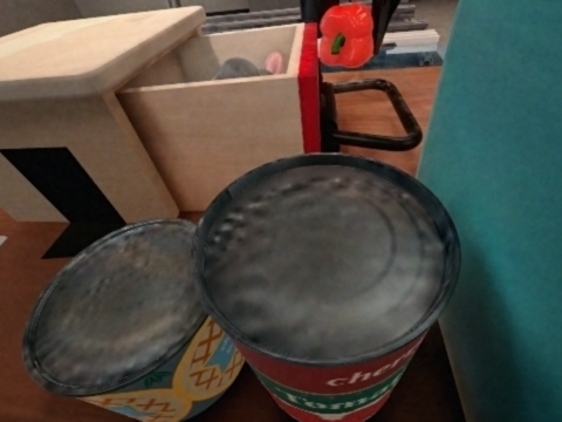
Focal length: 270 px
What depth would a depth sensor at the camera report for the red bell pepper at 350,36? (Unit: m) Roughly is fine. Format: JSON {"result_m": 0.21}
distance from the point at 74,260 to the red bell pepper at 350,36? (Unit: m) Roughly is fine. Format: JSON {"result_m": 0.23}
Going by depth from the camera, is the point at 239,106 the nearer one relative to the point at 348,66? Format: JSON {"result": true}
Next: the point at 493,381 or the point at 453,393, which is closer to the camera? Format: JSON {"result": "point at 493,381"}
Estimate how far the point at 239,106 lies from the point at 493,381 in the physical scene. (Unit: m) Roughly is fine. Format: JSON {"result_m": 0.14}
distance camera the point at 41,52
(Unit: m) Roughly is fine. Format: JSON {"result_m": 0.16}
